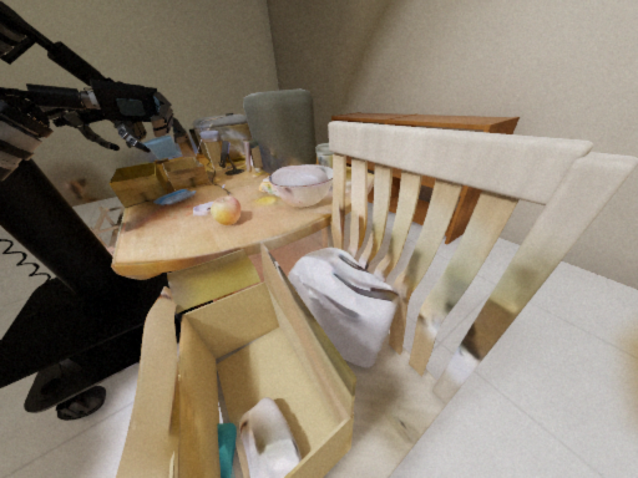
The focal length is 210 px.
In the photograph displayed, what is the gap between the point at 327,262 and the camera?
1.584 ft

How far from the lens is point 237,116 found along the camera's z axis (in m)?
1.064

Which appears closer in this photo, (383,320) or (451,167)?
(451,167)

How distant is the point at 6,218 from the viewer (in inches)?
23.71

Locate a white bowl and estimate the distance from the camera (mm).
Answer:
[288, 196], 586 mm

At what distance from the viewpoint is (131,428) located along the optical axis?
0.290 meters

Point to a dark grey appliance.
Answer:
[277, 123]

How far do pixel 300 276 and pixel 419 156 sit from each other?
0.320 m

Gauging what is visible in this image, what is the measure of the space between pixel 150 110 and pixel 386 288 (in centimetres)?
89.8

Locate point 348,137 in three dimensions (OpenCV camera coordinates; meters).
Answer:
(0.057, -0.199, 0.408)

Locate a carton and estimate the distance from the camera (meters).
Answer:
(167, 410), 0.311 meters

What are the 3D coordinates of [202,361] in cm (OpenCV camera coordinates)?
(-26.7, 28.1, 47.7)

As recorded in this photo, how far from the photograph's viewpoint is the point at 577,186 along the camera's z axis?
18.9cm

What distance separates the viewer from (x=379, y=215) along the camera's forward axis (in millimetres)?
433

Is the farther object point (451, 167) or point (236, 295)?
point (236, 295)

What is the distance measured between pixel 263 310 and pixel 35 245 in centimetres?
77.1

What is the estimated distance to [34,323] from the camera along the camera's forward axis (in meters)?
0.777

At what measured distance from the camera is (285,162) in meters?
0.836

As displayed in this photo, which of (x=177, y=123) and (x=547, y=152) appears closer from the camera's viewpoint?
(x=547, y=152)

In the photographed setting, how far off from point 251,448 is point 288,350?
0.701 ft

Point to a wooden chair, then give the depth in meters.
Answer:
(555, 166), 0.197 meters

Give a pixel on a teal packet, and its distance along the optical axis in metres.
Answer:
(229, 445), 0.416 metres
